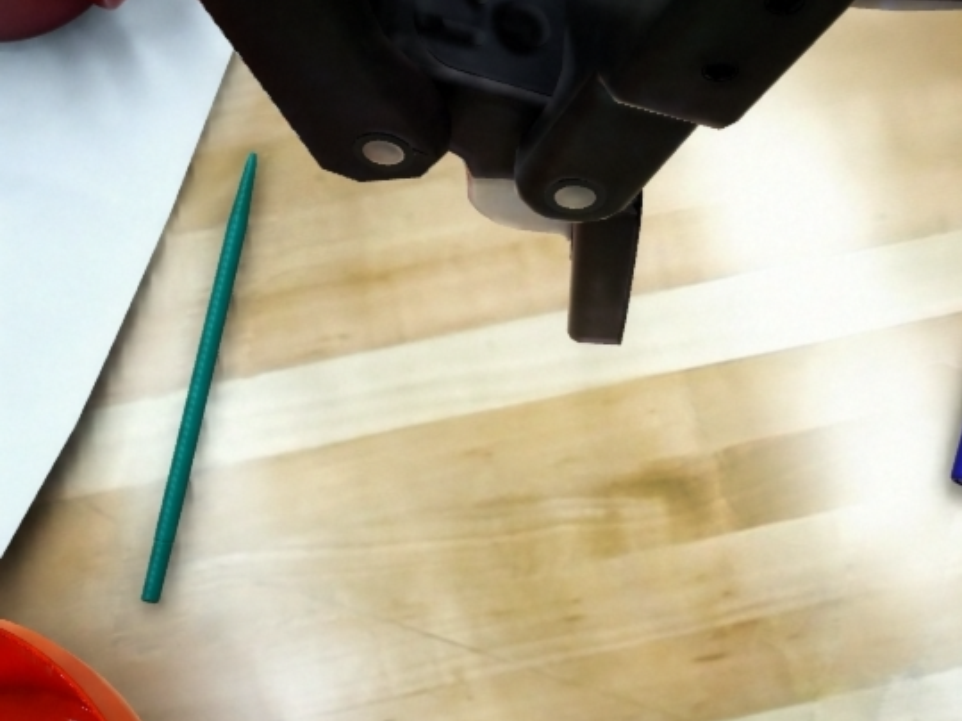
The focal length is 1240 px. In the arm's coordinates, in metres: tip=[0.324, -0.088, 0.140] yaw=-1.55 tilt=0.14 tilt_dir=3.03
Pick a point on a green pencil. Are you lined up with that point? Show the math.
Green pencil: at (236, 229)
Where the gripper would land: (676, 517)
Gap right in the picture ≈ -0.142 m
Gap up in the picture ≈ 0.083 m
Picture right, in the arm's axes = (cos(yaw), sin(yaw)) = (cos(-1.55), sin(-1.55)) = (0.021, -1.000)
Picture up, in the arm's axes = (-sin(yaw), cos(yaw)) = (1.000, 0.021)
Move = gap right · picture right + gap up · picture up = -0.142 · (0.021, -1.000) + 0.083 · (1.000, 0.021) = (0.080, 0.144) m
New position = tip + move = (0.324, -0.088) + (0.080, 0.144) = (0.404, 0.056) m
Length of the move = √(0.080² + 0.144²) = 0.165 m
Lined up (within 0.02 m)? 0.165 ≥ 0.02, so no
